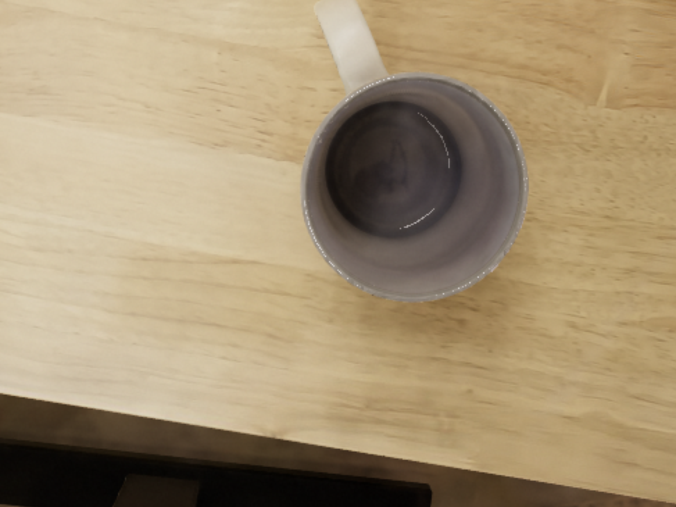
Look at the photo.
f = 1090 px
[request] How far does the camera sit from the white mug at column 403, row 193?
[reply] approximately 51.7 centimeters
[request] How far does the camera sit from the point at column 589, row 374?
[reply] approximately 54.1 centimeters
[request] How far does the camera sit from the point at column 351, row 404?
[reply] approximately 54.2 centimeters
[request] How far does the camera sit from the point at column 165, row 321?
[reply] approximately 53.4 centimeters
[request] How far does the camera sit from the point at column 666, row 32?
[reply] approximately 51.8 centimeters
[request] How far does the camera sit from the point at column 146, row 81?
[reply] approximately 51.7 centimeters
